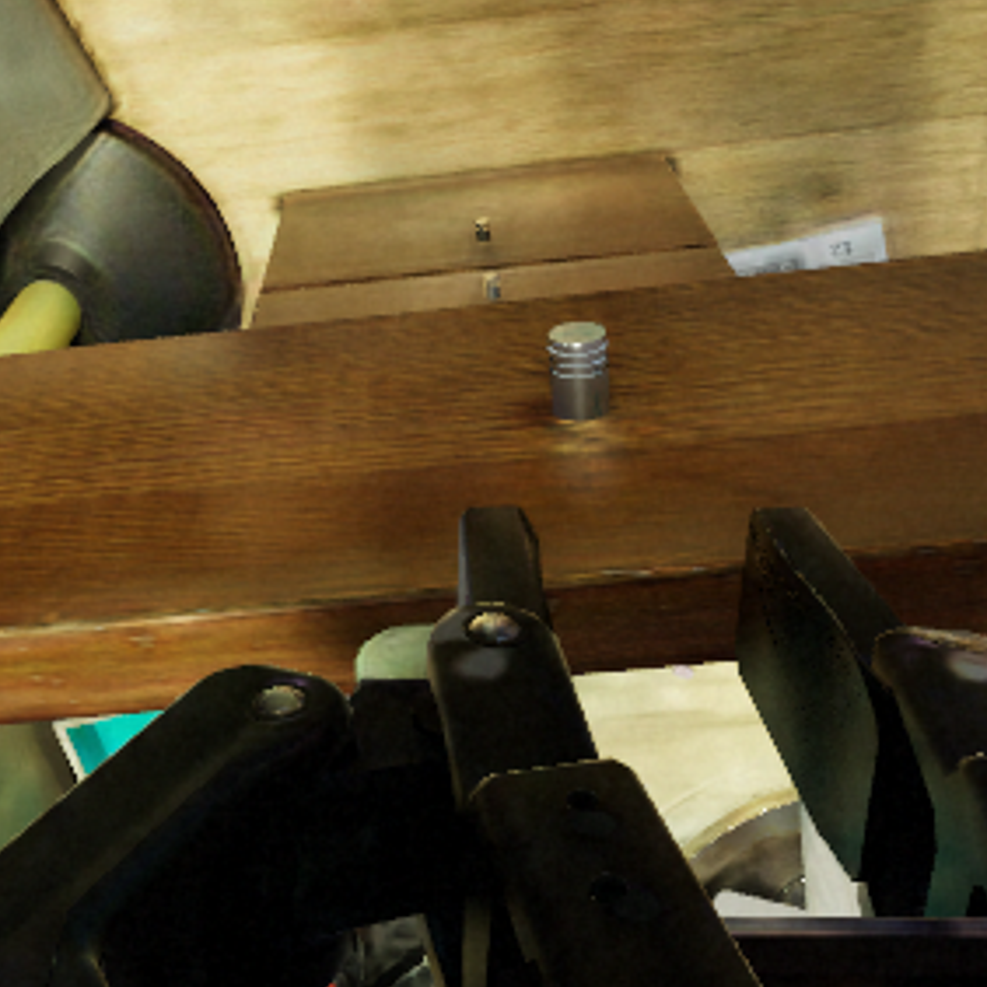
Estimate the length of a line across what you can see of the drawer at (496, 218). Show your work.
Actual size ≈ 34.9 cm
Edges: (273, 242), (689, 199)
Apparent size = √((689 − 273)² + (242 − 199)²) = 418 px
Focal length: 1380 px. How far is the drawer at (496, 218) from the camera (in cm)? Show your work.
Depth = focal length × actual size ÷ apparent size = 1380 × 34.9 ÷ 418 = 115.2 cm
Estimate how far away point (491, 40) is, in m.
1.23
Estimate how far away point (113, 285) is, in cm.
129.4
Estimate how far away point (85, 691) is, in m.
0.22
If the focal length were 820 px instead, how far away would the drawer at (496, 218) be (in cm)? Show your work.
Depth = focal length × actual size ÷ apparent size = 820 × 34.9 ÷ 418 = 68.5 cm
